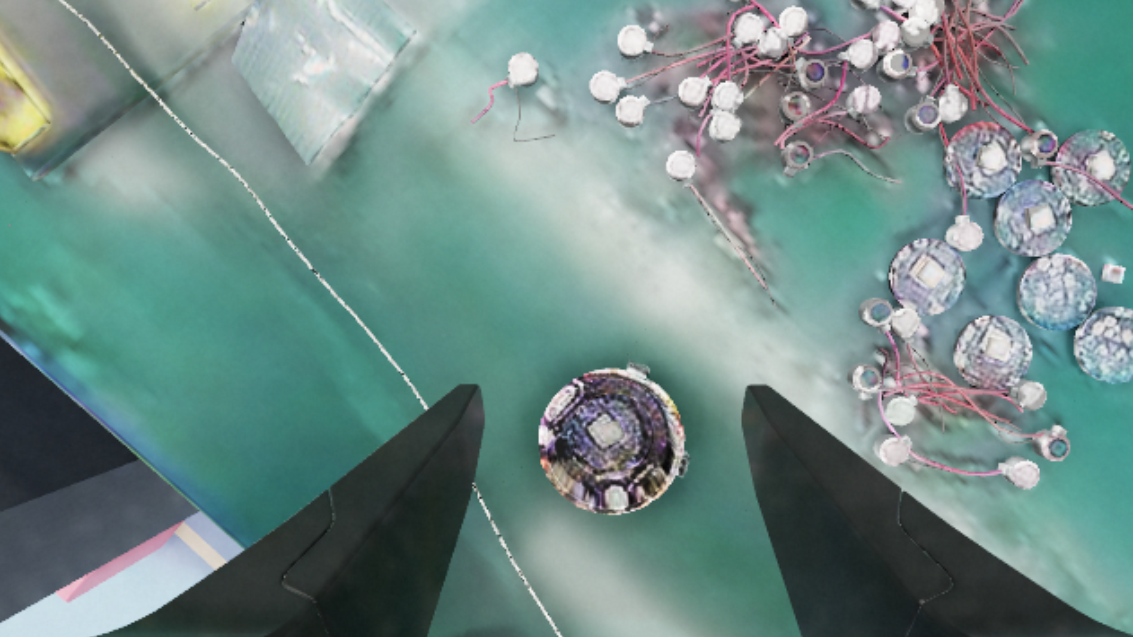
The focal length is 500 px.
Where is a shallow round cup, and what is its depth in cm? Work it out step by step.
Pixel: (607, 494)
Endpoints: (571, 381), (651, 502)
Span in pixels = √((651 - 571)² + (502 - 381)²) = 145 px
Physical span ≈ 3.8 cm
Depth = focal length × physical span / span in pixels = 500 × 3.8 / 145 = 13.1 cm
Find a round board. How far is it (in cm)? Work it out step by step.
Pixel: (1047, 280)
Endpoints: (1016, 291), (1096, 291)
Span in pixels = 1096 - 1016 = 80 px
Physical span ≈ 2.2 cm
Depth = focal length × physical span / span in pixels = 500 × 2.2 / 80 = 13.8 cm
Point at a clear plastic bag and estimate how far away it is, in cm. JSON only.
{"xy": [340, 54], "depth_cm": 13.5}
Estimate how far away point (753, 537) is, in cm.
14.3
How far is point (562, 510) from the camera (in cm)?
14.3
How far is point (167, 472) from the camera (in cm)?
14.2
